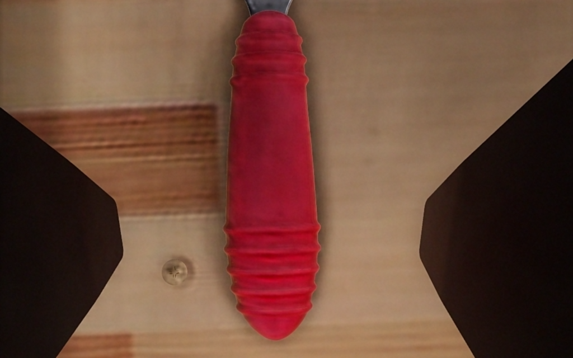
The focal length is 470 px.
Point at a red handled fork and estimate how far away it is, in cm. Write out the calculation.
Location: (267, 248)
Opposite edges: (226, 170), (313, 170)
Size in pixels = 313 − 226 = 87 px
True size ≈ 2.1 cm
Distance from the camera = focal length × true size / size in pixels = 470 × 2.1 / 87 = 11.3 cm
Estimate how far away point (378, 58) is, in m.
0.128
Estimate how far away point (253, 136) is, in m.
0.112
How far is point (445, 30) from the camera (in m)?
0.128
